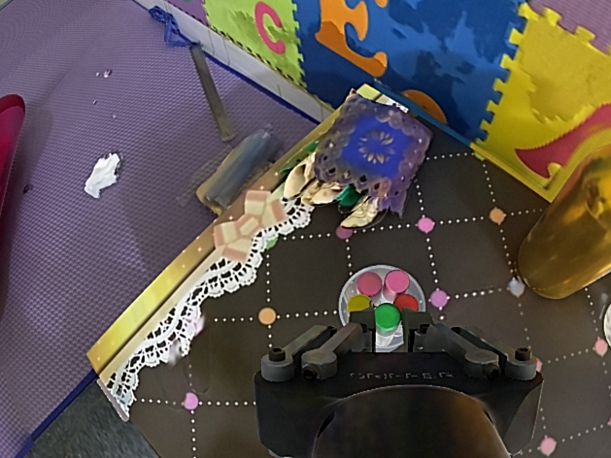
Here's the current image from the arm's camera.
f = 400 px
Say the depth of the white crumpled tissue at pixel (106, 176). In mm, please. 722 mm.
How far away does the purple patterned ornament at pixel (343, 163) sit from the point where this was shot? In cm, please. 34.9 cm.
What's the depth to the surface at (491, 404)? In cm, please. 9.5 cm.
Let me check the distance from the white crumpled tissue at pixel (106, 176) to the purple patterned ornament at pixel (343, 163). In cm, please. 57.0 cm.
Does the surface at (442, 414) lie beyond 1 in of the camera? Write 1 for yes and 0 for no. 1
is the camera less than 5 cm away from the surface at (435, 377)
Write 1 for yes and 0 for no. 0
